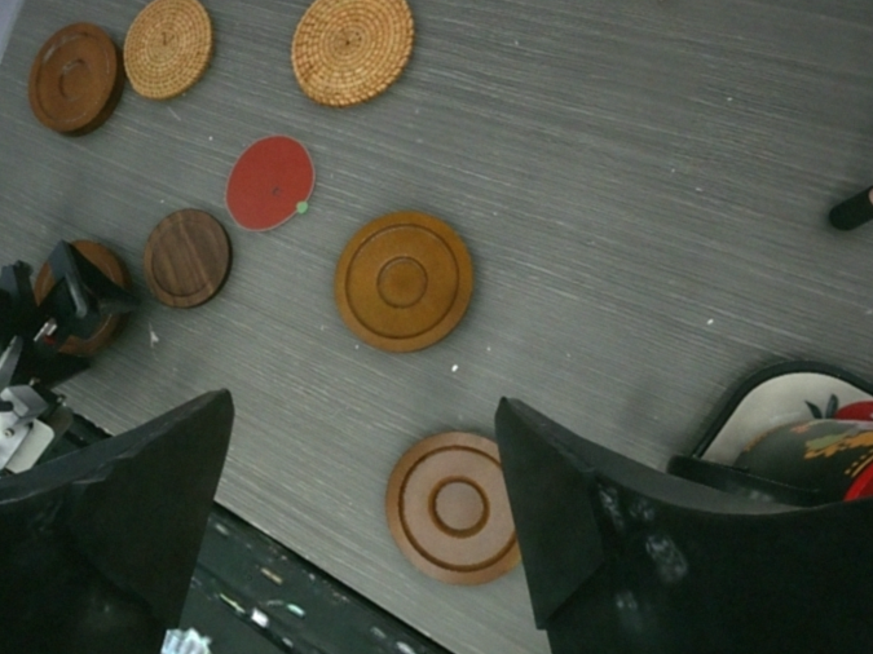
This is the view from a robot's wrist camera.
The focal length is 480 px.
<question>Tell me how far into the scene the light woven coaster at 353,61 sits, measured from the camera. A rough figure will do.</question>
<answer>39 cm</answer>
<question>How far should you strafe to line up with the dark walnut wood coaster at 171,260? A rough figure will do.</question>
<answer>left 18 cm</answer>
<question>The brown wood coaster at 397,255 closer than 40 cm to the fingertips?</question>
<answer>yes</answer>
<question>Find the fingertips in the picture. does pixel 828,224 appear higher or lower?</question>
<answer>higher</answer>
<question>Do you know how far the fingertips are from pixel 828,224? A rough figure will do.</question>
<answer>35 cm</answer>
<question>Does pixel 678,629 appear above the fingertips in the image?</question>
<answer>no</answer>
